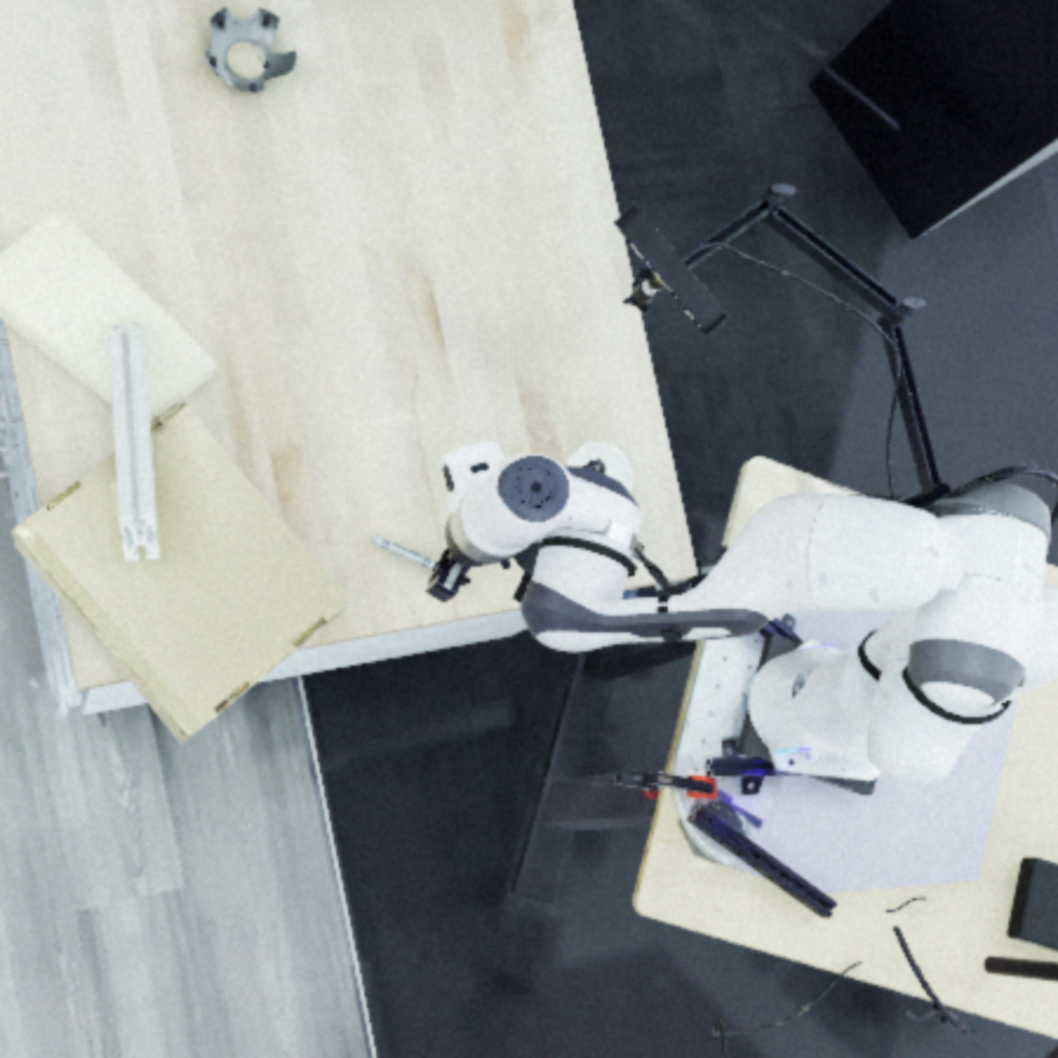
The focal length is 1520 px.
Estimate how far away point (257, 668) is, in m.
1.76
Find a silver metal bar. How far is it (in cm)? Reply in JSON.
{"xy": [132, 424], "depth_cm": 172.7}
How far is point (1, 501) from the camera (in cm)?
263.9
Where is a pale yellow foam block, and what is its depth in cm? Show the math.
Pixel: (45, 309)
Endpoints: (57, 361), (134, 282)
Apparent size = √((134 − 57)² + (361 − 282)²) = 110 px
True size ≈ 13.1 cm
Distance from the camera = focal length × true size ÷ apparent size = 1520 × 13.1 ÷ 110 = 181.0 cm
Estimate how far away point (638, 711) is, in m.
2.91
